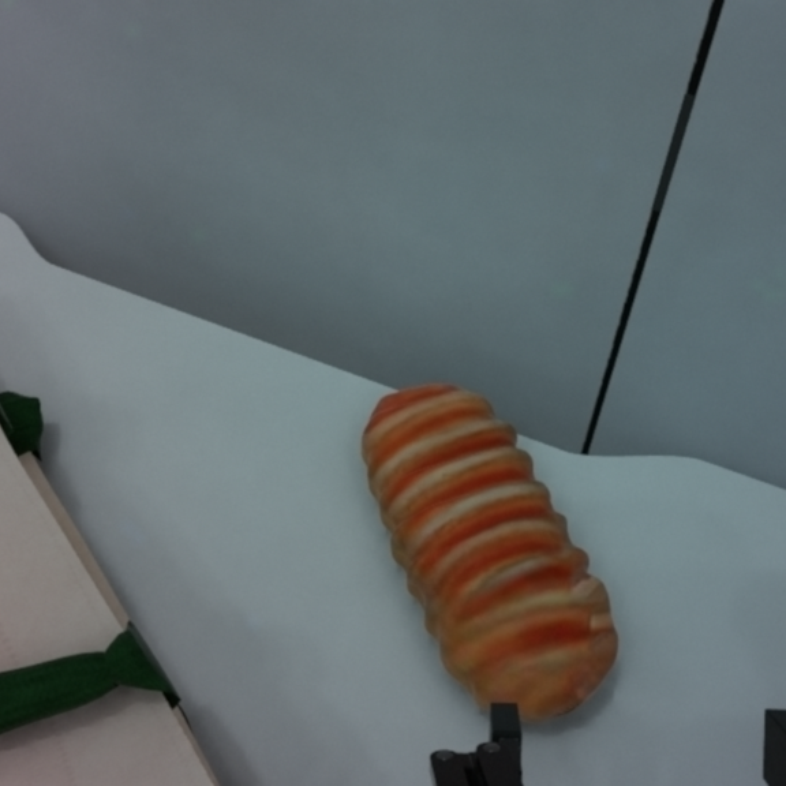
Planning a pinch grasp on the orange ridged bread @ (531, 599): how wide is it? [centimetres]
=> 6.4
What is the depth value of the orange ridged bread @ (531, 599)? [centimetres]
=> 26.0
what depth is the cream handbag @ (73, 682) at
[centimetres]
=> 18.8
Not the pixel distance, the real one: how far is the orange ridged bread @ (531, 599) from the cream handbag @ (73, 682)? [centimetres]
=> 13.9
